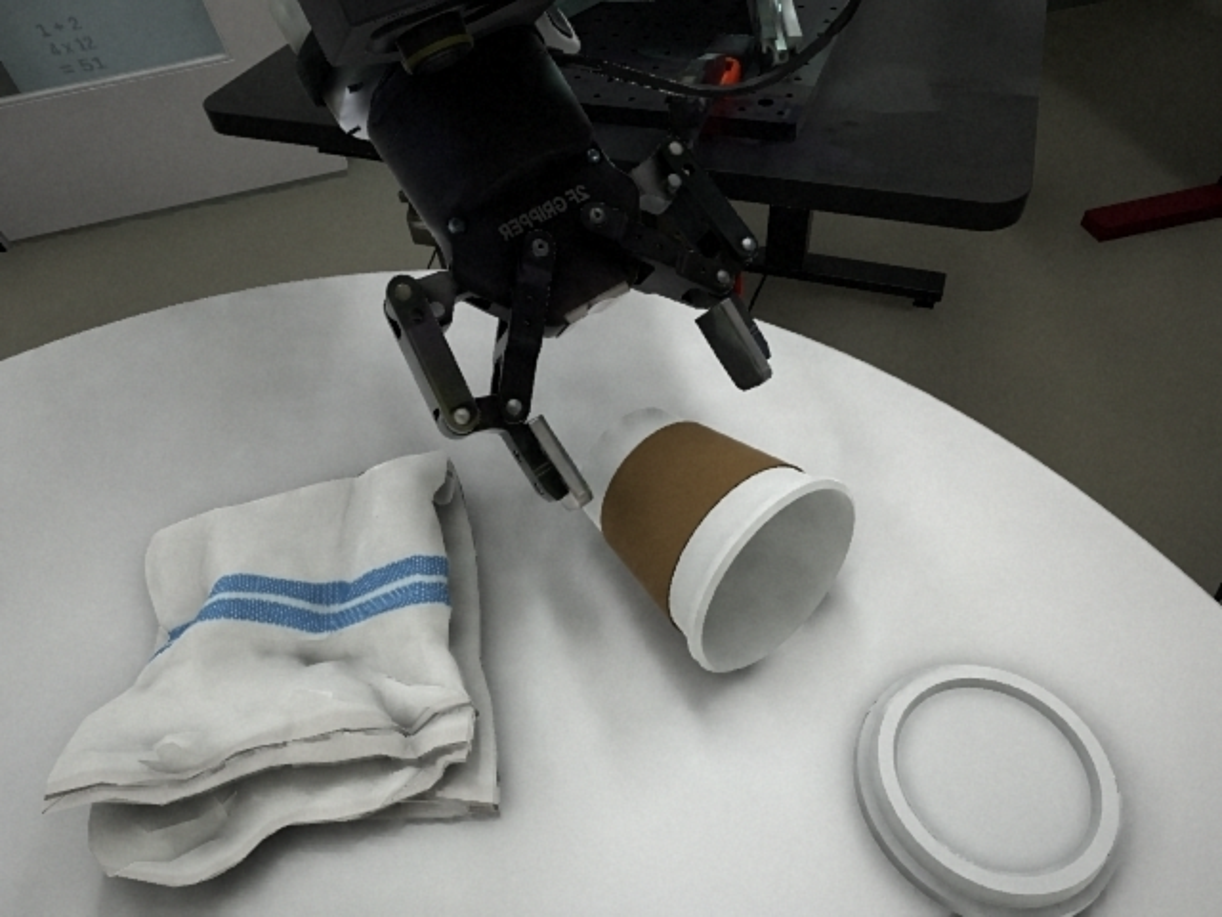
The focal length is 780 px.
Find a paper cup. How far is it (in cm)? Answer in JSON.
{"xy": [694, 554], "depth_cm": 27.8}
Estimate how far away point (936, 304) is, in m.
1.56
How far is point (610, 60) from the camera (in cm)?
57.4
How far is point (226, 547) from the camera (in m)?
0.34
